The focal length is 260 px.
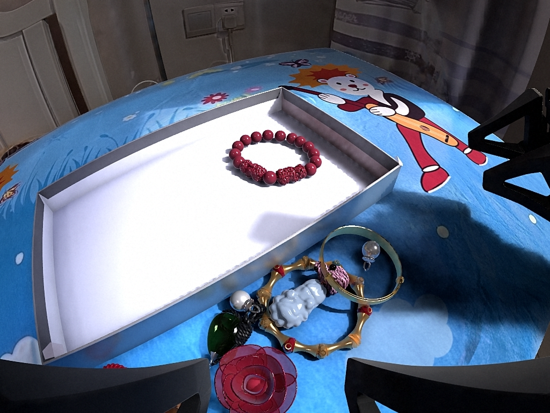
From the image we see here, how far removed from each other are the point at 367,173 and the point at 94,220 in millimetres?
262

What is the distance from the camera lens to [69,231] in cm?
19.4

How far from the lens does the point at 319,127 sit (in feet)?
0.89

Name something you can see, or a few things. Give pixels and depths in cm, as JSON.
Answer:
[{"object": "red rose", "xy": [239, 387], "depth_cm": 11.7}, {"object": "dark red bead bracelet", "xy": [295, 176], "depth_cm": 22.4}, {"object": "green pendant", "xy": [227, 339], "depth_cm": 13.7}, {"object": "pearl pendant", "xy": [241, 301], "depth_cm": 15.0}, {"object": "gold bangle", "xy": [395, 257], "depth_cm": 17.5}, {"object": "pale carved pendant", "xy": [297, 312], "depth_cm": 14.4}]

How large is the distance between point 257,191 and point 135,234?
0.359 feet

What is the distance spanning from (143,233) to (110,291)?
5.5cm

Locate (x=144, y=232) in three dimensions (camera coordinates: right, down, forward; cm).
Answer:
(-10.7, 2.1, 19.5)

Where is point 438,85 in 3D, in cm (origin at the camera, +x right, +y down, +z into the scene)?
(41.7, -30.7, 52.6)

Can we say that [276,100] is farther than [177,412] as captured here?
Yes

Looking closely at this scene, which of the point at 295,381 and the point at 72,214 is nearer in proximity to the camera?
the point at 295,381

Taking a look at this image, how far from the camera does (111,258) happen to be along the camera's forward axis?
0.18 metres

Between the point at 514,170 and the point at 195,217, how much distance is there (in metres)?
0.23

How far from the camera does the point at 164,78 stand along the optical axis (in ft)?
2.06

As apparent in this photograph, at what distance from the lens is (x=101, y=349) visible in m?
0.12

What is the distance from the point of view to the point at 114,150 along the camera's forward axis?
0.724 ft

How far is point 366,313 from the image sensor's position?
0.481 ft

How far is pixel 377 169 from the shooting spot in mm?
226

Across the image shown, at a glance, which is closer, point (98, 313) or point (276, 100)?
point (98, 313)
